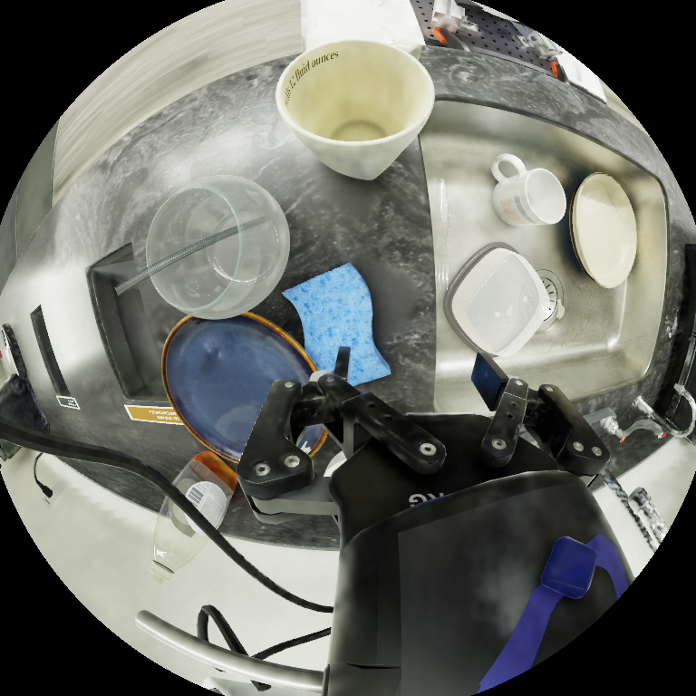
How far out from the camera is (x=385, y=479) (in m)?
0.068

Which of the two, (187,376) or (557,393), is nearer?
(557,393)

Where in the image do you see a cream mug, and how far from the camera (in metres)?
(390, 91), 0.120 metres

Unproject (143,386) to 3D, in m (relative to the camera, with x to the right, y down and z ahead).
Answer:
(-0.402, 0.076, 0.384)

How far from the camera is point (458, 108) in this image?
185mm

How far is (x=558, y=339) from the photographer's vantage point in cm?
38.9

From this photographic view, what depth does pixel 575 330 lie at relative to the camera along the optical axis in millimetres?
380

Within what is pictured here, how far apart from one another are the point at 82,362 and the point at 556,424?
680 millimetres

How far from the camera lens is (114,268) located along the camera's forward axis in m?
0.311

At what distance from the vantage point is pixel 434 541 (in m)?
0.032

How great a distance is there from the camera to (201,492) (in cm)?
27.9

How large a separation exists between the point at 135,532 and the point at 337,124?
0.656 meters

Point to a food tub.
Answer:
(480,300)

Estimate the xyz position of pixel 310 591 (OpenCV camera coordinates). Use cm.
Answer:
(-4.7, 30.3, 21.1)

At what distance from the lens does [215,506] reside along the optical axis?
28.4 cm

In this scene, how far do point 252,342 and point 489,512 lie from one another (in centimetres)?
26.1

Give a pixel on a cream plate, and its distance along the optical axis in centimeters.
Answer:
[602, 242], 28.6 centimeters

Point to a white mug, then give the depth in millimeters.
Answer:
(517, 205), 260 millimeters

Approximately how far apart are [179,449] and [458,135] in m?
0.682

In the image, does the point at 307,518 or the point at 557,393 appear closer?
the point at 557,393

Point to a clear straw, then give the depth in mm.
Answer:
(179, 254), 155 mm

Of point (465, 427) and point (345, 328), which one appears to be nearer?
point (465, 427)
